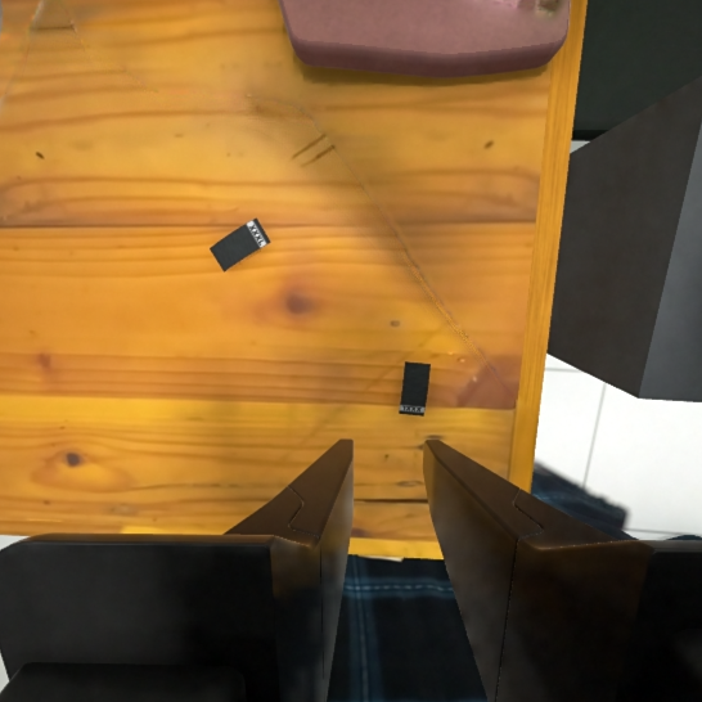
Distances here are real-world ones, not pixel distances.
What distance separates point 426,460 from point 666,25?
0.44m

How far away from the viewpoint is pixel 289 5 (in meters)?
0.14

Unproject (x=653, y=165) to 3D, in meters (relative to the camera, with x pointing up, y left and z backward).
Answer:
(0.089, -0.146, -0.184)

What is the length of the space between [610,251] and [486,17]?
0.454ft

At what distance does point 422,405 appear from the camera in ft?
0.61

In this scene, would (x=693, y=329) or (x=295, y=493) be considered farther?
(x=693, y=329)

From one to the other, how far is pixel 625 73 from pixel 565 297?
0.23 m

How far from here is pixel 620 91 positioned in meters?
0.33

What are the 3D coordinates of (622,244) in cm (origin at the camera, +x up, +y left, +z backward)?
(5.6, -14.5, -20.2)

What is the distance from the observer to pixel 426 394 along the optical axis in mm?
184

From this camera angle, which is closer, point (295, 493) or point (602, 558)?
point (602, 558)

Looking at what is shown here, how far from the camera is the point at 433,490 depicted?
0.309 ft

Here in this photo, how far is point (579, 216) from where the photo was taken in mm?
248

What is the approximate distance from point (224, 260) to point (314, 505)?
0.14m

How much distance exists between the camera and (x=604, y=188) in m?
0.22

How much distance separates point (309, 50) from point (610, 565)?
0.17m

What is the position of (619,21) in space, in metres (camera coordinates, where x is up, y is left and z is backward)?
(0.272, -0.222, -0.317)

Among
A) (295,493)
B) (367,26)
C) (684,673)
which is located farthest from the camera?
(367,26)

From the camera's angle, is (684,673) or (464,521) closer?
(684,673)

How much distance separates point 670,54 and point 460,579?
1.483 feet

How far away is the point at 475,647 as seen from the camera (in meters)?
0.07

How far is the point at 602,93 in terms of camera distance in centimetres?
32.8

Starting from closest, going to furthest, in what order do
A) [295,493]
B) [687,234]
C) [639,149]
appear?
[295,493] → [687,234] → [639,149]
